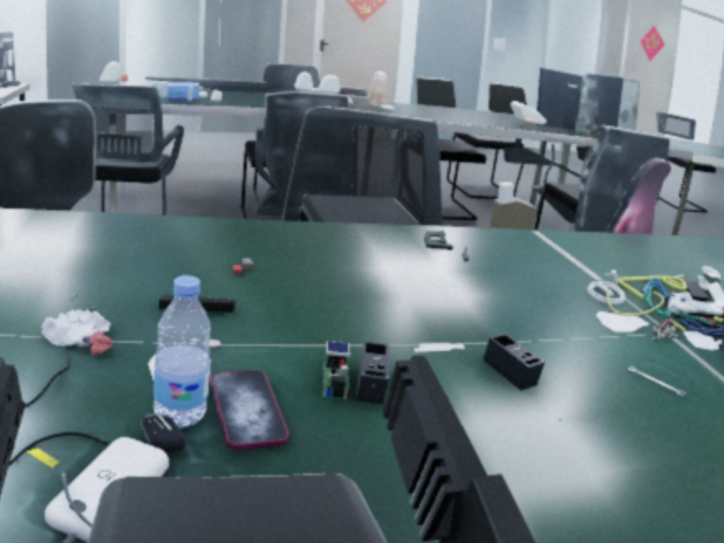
Distance, the red cased phone at (x=237, y=399) to the clear water bottle at (x=186, y=343)?
A. 3.3 cm
B. 9.0 cm
C. 14.8 cm
D. 5.5 cm
-> C
Distance, pixel (x=633, y=381) to pixel (x=43, y=267)?
A. 111.8 cm
B. 249.8 cm
C. 167.1 cm
D. 74.8 cm
-> A
Distance, pixel (x=365, y=300) to pixel (x=681, y=388)?
A. 28.2 cm
B. 61.9 cm
-> B
Distance, pixel (x=116, y=234) to pixel (x=199, y=394)?
A. 69.4 cm
B. 36.2 cm
C. 18.9 cm
D. 9.9 cm
-> A
